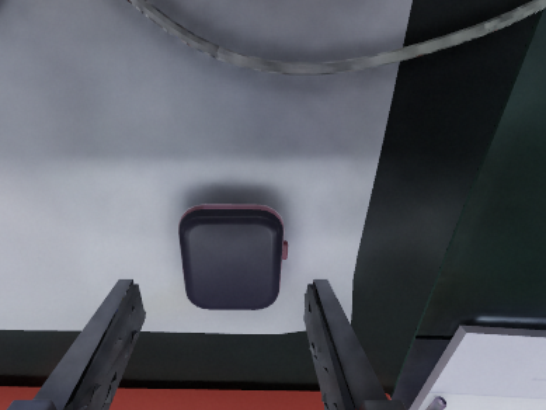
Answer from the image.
The sideways and vertical offset from the gripper's axis to the pen @ (434, 406) is 16.1 cm right and 17.8 cm down.
Ignoring sideways offset, the pen @ (434, 406) is ahead of the fingertips along the tool axis by 6.6 cm.
With respect to the gripper tips, the lateral displacement of the cable is 1.2 cm right.
The sideways and vertical offset from the gripper's axis to the watch is 0.4 cm right and 1.4 cm up.
In the pointing direction, the distance still to close between the jaws and the watch is 1.4 cm.
Distance from the fingertips to the surface at (134, 114): 6.7 cm.
